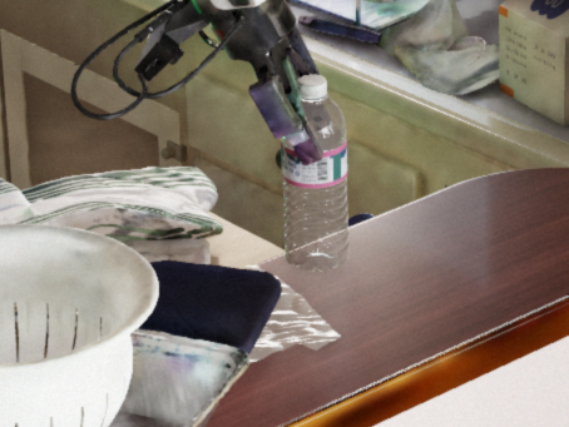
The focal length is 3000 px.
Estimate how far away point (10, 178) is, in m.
4.604
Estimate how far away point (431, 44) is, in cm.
380.5
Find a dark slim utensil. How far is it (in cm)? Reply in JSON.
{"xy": [313, 24], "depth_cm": 391.9}
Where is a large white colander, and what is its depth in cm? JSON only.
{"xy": [13, 400], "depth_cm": 249.2}
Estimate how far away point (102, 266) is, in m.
2.642
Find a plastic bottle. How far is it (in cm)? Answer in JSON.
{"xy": [328, 229], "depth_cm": 290.7}
